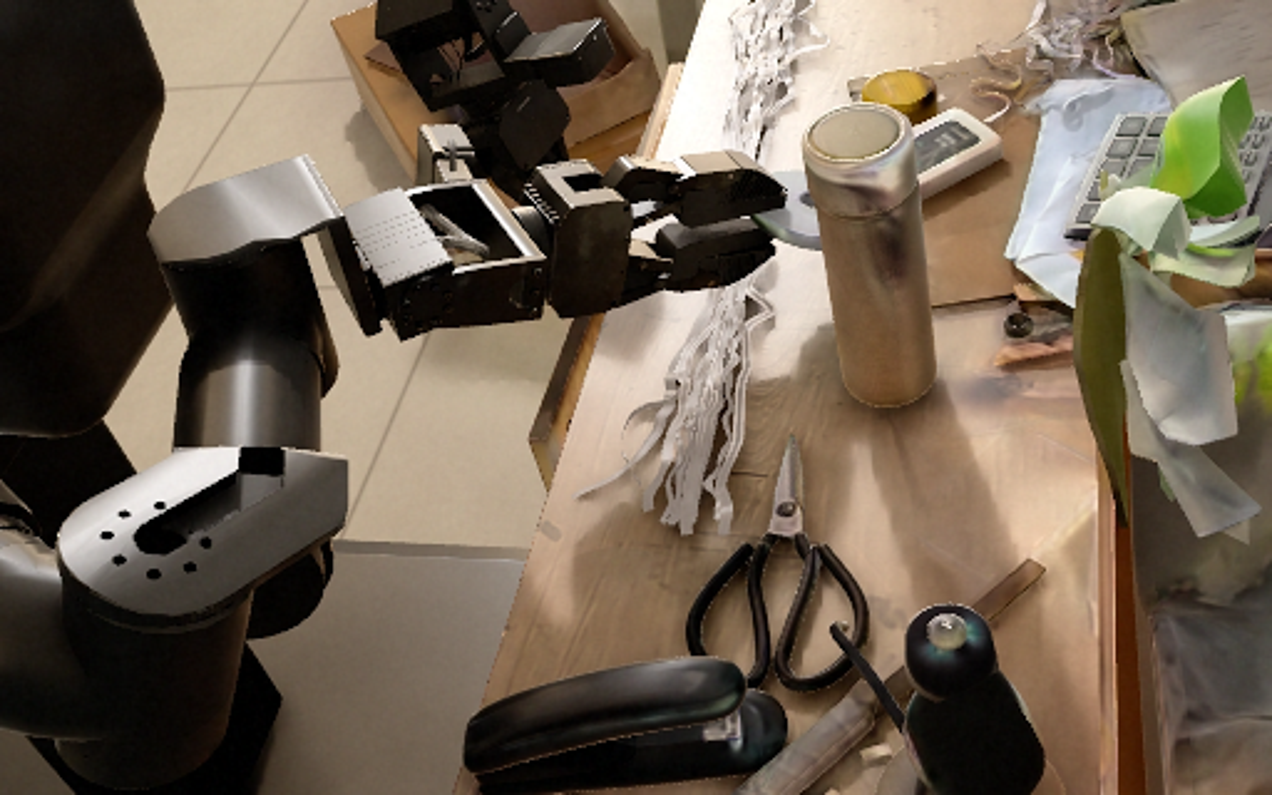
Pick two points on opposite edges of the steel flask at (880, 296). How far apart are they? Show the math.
Physical size ≈ 5.9 cm
Endpoints: (830, 304), (928, 290)
Size in pixels = √((928 − 830)² + (304 − 290)²) = 99 px
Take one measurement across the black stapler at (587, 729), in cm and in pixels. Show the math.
Physical size ≈ 17.1 cm
Endpoints: (462, 743), (784, 708)
Size in pixels = √((784 − 462)² + (743 − 708)²) = 324 px
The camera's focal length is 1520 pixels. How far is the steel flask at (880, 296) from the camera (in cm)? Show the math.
Depth = focal length × physical size ÷ size in pixels = 1520 × 5.9 ÷ 99 = 90.6 cm
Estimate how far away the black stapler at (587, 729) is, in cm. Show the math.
Depth = focal length × physical size ÷ size in pixels = 1520 × 17.1 ÷ 324 = 80.2 cm
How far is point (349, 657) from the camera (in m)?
1.550
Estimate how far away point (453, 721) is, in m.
1.467
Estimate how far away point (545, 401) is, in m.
1.110
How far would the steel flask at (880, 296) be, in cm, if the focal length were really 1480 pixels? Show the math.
Depth = focal length × physical size ÷ size in pixels = 1480 × 5.9 ÷ 99 = 88.2 cm
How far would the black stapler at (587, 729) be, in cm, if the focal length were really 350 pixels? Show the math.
Depth = focal length × physical size ÷ size in pixels = 350 × 17.1 ÷ 324 = 18.5 cm
